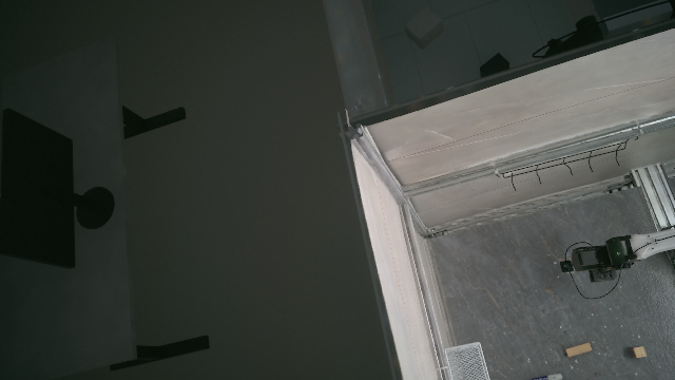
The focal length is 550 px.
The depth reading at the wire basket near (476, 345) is 159 centimeters.
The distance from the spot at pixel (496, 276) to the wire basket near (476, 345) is 38 centimeters.
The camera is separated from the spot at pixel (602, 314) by 178 centimeters.
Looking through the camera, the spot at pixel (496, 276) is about 191 centimeters away.
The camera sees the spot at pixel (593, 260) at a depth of 153 centimeters.
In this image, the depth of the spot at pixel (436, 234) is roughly 201 centimeters.
